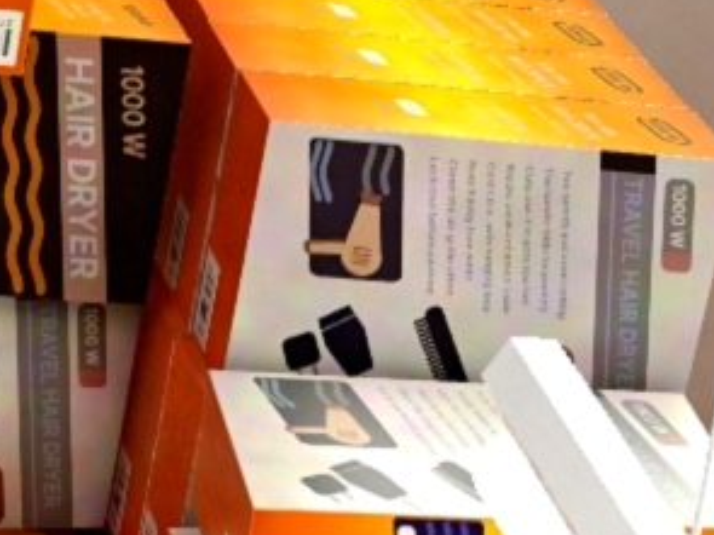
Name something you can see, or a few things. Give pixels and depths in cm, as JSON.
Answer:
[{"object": "hair dryer box", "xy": [533, 66], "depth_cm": 135.5}]

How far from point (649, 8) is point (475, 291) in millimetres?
676

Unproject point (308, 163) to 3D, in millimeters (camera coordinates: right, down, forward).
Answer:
(-18, -38, 1250)

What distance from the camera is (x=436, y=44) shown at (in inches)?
53.51

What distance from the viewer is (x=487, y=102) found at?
4.274 ft

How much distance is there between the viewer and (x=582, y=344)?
1.309 meters

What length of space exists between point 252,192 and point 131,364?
0.154 m

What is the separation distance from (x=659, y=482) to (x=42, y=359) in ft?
0.895

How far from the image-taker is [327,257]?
4.158ft

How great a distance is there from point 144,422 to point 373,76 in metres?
0.174

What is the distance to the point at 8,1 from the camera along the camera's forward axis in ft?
3.993

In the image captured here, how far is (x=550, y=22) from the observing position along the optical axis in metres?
1.415

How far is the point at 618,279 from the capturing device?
1.301 meters

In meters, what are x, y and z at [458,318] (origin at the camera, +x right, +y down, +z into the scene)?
(0.038, 0.019, 1.291)

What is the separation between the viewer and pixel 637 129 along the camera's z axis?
1.305m
